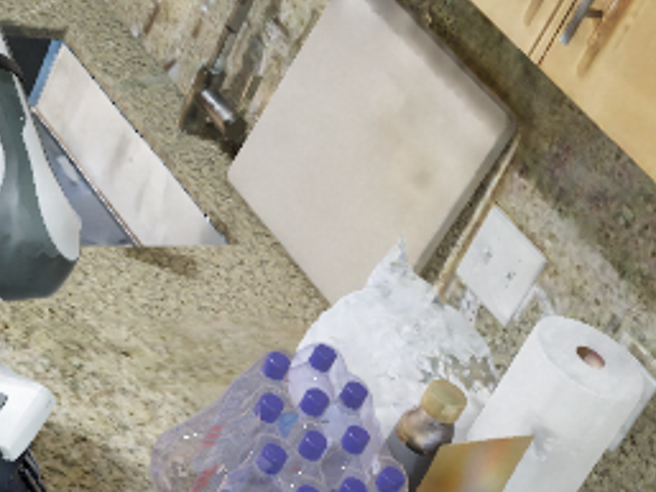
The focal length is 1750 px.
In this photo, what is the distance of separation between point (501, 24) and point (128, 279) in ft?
2.159

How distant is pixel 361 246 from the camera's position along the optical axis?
240.1 cm

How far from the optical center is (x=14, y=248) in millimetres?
1386

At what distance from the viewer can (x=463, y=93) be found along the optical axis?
229.6cm

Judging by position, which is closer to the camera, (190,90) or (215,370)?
(215,370)

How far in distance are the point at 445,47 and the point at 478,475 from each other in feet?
2.127

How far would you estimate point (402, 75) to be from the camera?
2373 millimetres

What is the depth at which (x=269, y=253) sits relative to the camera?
248.4 cm

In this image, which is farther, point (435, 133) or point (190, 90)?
point (190, 90)

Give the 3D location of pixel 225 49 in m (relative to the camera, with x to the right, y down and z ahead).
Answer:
(-0.148, -0.287, 2.606)

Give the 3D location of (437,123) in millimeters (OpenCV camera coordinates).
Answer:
(145, -162, 2323)

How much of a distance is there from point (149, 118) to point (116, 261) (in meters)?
0.410

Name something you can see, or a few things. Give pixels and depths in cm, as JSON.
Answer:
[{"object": "cutting board", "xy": [368, 98], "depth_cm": 241.2}]

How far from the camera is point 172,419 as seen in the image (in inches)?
81.78

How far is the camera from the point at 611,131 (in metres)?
1.770

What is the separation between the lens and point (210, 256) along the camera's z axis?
7.910ft

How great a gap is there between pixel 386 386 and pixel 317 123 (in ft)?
1.793
